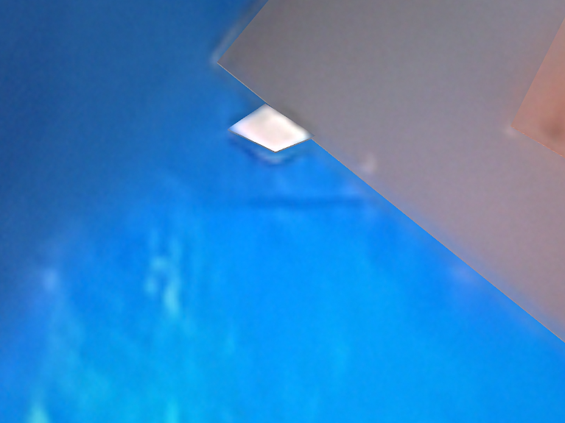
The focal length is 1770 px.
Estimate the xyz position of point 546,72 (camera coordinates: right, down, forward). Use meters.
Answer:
(0.154, -0.081, 1.028)

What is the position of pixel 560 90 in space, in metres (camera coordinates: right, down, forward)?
(0.161, -0.070, 1.024)

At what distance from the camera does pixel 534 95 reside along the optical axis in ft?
3.357

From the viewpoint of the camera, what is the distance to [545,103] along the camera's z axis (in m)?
1.022

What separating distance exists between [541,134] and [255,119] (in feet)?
0.540

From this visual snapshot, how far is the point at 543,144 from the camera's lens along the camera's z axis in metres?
1.014

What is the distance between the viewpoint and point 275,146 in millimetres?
1012

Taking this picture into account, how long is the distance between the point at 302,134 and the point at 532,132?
0.133 metres

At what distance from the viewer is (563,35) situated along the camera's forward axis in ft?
3.394

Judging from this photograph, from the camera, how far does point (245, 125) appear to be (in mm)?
1016

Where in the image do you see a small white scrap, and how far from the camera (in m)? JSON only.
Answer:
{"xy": [252, 129], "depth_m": 1.015}

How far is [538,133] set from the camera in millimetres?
1016

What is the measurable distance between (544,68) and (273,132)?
162mm

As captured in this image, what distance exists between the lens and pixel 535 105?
40.22 inches
